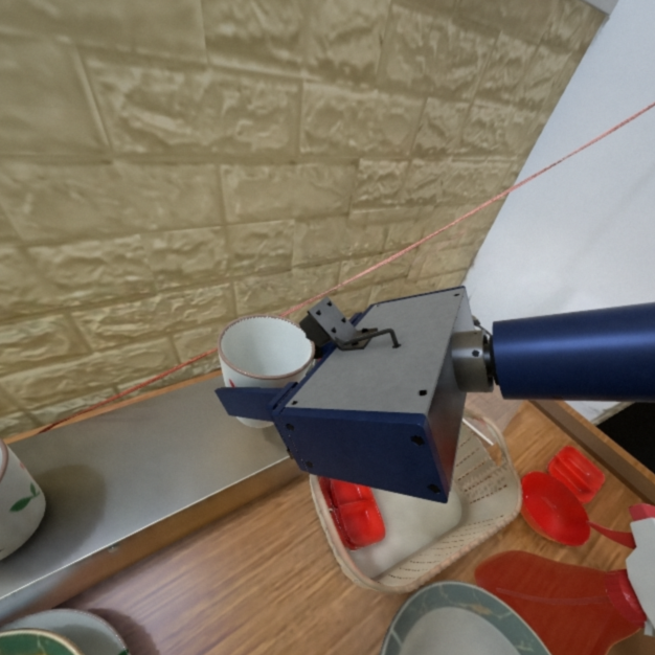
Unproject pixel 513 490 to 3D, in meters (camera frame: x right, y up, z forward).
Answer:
(0.209, -0.183, 0.317)

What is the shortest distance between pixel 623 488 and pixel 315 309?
23.61 inches

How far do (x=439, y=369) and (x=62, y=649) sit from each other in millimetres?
342

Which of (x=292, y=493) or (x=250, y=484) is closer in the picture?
(x=250, y=484)

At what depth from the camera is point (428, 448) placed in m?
0.110

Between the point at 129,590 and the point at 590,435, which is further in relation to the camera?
the point at 590,435

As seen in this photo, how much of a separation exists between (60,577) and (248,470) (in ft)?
0.546

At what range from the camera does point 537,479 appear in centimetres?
40.9

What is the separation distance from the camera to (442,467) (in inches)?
4.66

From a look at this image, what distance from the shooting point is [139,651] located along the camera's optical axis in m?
0.265

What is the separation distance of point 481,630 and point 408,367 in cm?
32.2

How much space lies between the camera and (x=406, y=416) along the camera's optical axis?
11.2 cm

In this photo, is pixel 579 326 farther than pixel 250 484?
No

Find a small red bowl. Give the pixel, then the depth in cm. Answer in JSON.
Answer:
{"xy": [555, 519], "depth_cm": 39.1}

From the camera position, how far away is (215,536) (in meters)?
0.333

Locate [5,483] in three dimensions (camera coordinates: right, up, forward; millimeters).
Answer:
(-223, -109, 199)

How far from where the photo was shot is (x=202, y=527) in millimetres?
337

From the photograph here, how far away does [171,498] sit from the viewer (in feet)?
0.910
